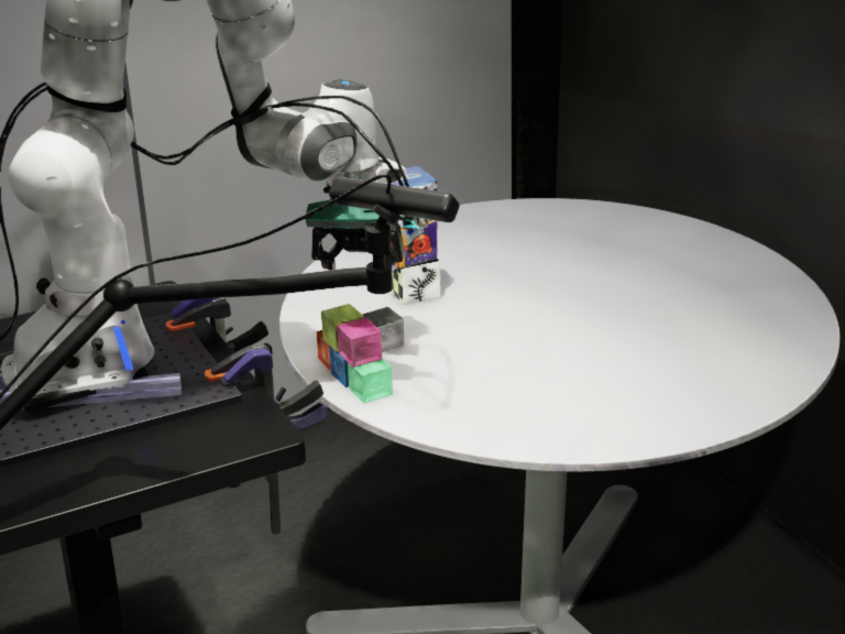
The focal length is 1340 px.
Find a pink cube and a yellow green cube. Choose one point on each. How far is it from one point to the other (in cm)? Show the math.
Pink cube: at (362, 334), depth: about 214.7 cm
Yellow green cube: at (331, 314), depth: about 220.8 cm
Offset in the image plane: about 6.2 cm
Depth offset = 220.8 - 214.7 = 6.1 cm
Distance = sqrt(offset in the image plane^2 + depth offset^2) = sqrt(6.2^2 + 6.1^2) = 8.7 cm
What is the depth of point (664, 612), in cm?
280.0
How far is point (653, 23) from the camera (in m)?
2.994
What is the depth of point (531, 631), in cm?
274.1
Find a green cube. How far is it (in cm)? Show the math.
Pixel: (381, 383)
Edges: (367, 363), (373, 400)
Size in the image = sqrt((373 - 367)^2 + (400 - 363)^2) = 37 px
True size: about 6.1 cm
Depth = focal length * true size / size in the image = 1340 * 6.1 / 37 = 220.9 cm
